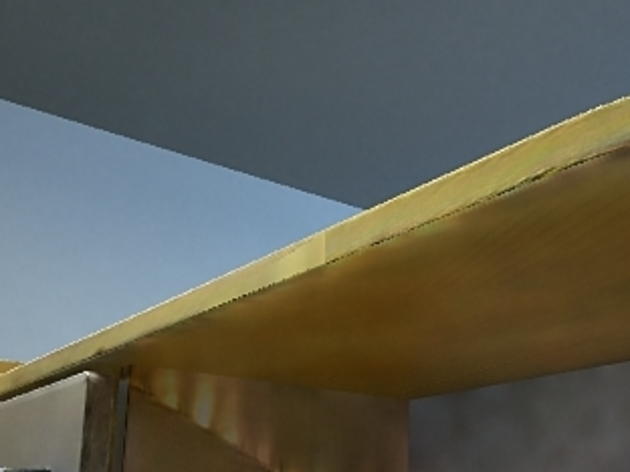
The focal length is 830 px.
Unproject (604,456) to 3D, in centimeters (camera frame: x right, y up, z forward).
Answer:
(9.8, -7.4, 26.2)

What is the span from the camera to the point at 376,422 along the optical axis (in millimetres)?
338

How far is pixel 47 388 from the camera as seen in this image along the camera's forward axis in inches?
12.12

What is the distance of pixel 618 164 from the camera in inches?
4.93

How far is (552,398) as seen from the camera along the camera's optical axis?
28.7 cm

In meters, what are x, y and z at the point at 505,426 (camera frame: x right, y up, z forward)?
(0.072, -0.072, 0.302)

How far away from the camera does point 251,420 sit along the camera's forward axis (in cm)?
30.6

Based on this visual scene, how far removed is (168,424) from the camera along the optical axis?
0.947ft

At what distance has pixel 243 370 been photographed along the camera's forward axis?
29.4 cm

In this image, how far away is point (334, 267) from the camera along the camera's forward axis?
18.0cm

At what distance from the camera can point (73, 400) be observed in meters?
0.283
